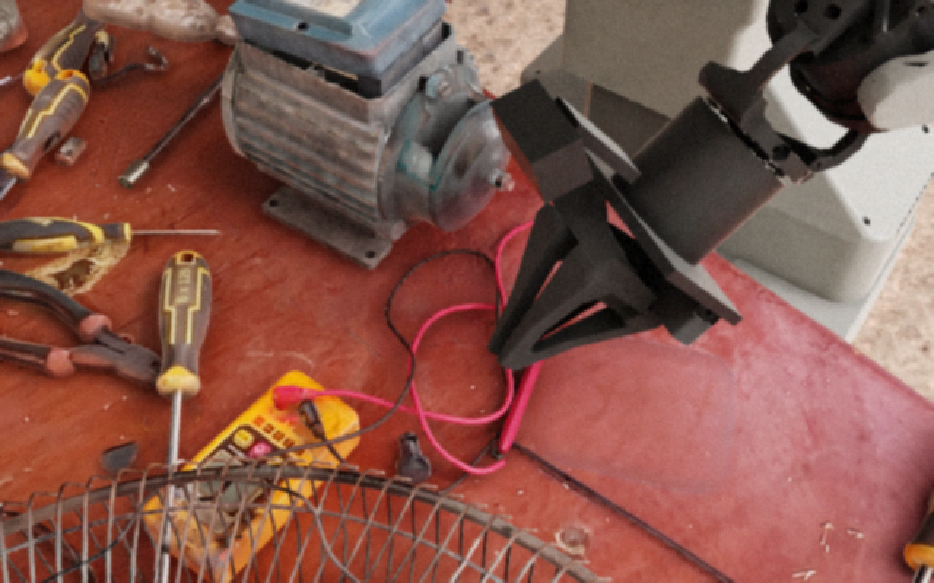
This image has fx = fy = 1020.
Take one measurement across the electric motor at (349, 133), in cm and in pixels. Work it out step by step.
Physical size ≈ 13.7 cm
Opposite edges: (265, 171), (478, 76)
Apparent size = sqrt((478 - 265)^2 + (171 - 76)^2) = 233 px
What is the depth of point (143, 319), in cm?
58.4
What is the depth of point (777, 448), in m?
0.533
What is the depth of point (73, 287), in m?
0.598
